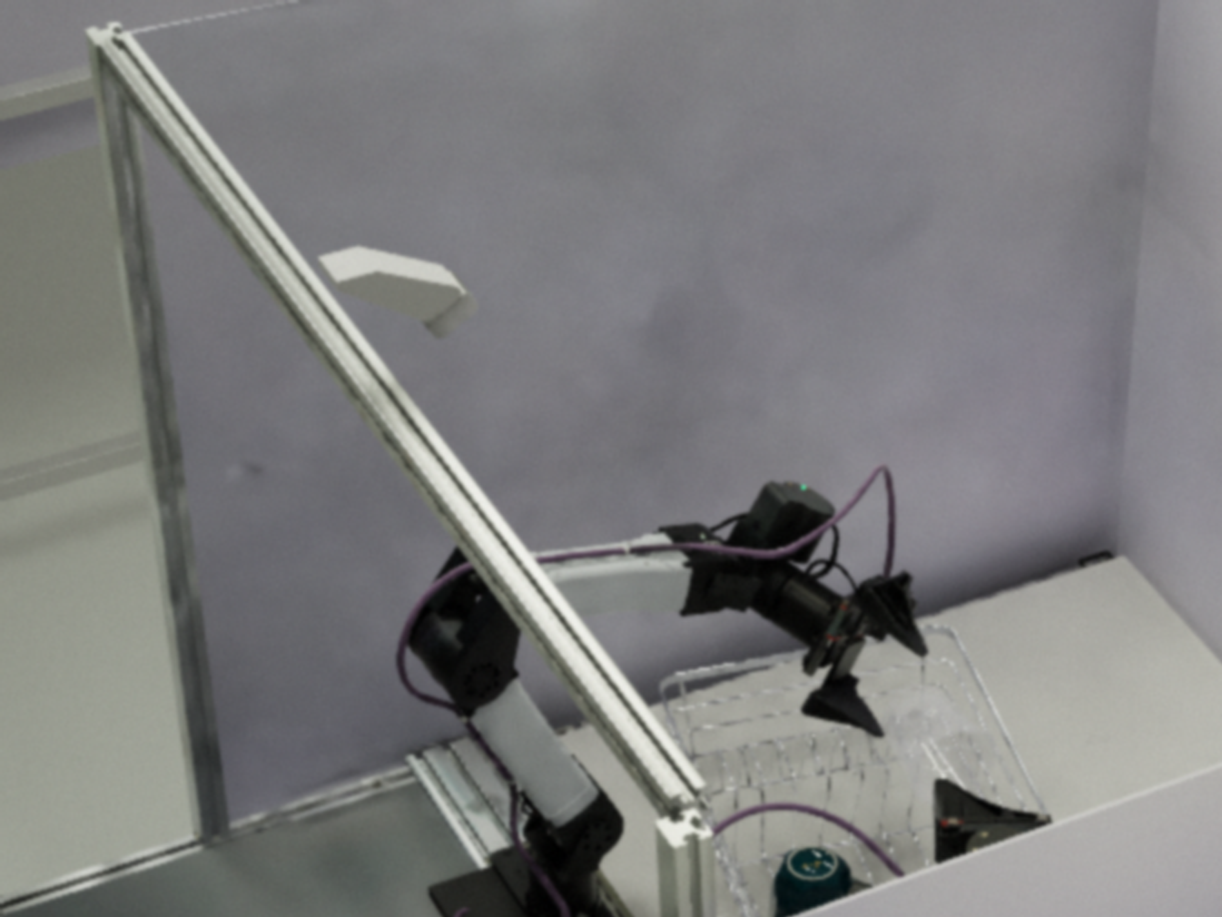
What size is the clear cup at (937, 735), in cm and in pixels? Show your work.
Actual size ≈ 10.5 cm
Endpoints: (913, 685), (963, 790)
Size in the image = √((963 − 913)² + (790 − 685)²) = 116 px
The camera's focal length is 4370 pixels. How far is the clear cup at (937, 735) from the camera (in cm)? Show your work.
Distance = focal length × actual size ÷ size in the image = 4370 × 10.5 ÷ 116 = 395.6 cm
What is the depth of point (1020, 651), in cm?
452.4
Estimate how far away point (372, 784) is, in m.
4.350
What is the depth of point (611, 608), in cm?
396.8
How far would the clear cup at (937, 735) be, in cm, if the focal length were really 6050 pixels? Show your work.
Distance = focal length × actual size ÷ size in the image = 6050 × 10.5 ÷ 116 = 547.6 cm
